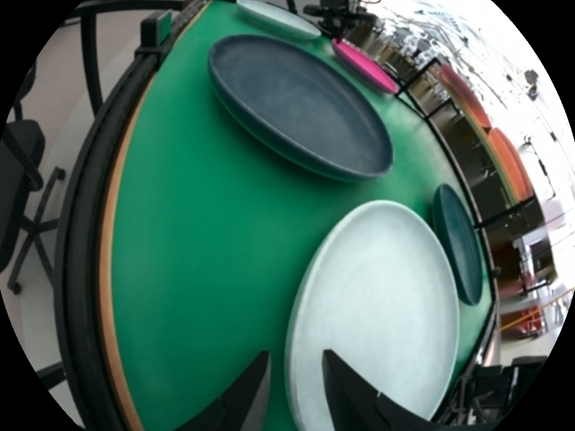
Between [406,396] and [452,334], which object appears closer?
[406,396]

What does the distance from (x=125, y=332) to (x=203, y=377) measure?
1.71 inches

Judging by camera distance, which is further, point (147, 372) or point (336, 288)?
point (336, 288)

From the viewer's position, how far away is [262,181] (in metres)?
0.13

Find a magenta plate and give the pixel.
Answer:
(349, 52)

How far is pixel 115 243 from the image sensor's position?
0.08 metres

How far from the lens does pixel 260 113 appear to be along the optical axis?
0.14 m

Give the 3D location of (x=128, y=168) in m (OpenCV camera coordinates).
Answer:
(-0.092, -0.027, 0.091)

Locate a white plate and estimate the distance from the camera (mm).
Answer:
(283, 20), 340 mm

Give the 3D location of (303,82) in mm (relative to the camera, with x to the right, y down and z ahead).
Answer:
(19, -156, 204)

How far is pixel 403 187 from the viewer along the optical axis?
0.23 metres

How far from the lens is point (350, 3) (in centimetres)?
23.9

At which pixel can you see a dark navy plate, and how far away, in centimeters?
[269,74], 17.7 centimeters

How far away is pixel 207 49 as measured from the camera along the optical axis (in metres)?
0.16

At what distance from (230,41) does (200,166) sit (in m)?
0.13

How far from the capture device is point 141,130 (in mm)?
99

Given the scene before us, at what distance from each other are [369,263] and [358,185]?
0.07 meters

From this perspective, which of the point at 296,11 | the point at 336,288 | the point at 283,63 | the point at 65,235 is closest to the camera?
the point at 65,235

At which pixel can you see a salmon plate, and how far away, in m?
[506,140], 0.230 m

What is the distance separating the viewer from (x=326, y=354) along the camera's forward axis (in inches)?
2.65

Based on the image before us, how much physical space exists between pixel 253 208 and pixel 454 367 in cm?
34.2

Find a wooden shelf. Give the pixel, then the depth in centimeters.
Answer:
[448, 88], 31.0 centimeters
